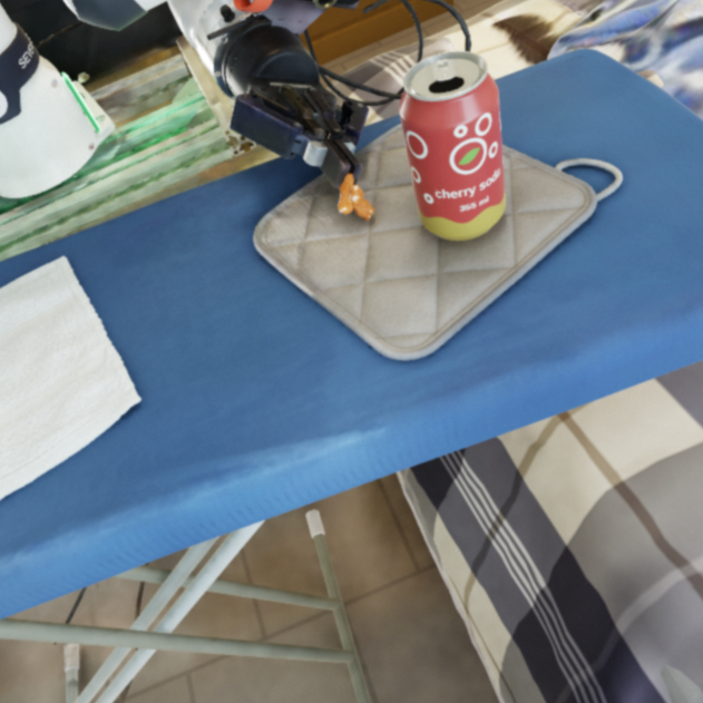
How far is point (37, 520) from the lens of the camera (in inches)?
17.22

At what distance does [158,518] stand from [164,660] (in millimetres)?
1005

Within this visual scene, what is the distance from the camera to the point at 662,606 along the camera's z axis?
52.9 centimetres

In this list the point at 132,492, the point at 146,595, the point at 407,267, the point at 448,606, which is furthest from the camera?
the point at 146,595

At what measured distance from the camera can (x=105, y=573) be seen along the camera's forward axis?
0.446 m

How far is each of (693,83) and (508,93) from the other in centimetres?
29.7

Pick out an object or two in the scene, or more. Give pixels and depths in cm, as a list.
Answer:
- white towel (25, 363): 53.0 cm
- red can (456, 145): 43.1 cm

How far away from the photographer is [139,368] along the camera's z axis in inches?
19.89

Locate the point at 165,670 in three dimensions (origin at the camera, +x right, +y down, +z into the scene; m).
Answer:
(-0.356, 0.609, 1.262)

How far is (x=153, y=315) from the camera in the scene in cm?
54.0

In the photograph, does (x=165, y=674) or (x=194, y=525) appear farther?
(x=165, y=674)

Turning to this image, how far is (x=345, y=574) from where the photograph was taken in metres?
1.303

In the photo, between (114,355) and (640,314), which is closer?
(640,314)

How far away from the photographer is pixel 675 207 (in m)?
0.493

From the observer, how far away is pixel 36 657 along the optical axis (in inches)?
52.27

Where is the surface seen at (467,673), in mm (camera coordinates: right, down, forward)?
(199, 554, 1158)

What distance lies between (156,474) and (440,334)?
0.212m

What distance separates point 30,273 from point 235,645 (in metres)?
0.646
